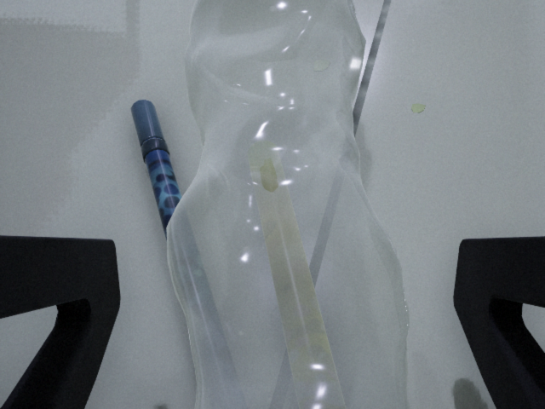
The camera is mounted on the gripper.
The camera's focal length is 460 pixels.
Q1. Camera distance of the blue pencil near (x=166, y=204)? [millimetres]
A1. 136mm

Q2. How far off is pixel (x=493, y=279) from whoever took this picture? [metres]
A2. 0.077m

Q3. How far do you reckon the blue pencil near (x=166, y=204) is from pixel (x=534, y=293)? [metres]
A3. 0.098m

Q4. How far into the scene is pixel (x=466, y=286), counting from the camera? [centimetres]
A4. 8.8cm

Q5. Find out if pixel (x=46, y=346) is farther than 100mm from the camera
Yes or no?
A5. No

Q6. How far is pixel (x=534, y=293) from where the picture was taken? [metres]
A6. 0.066m

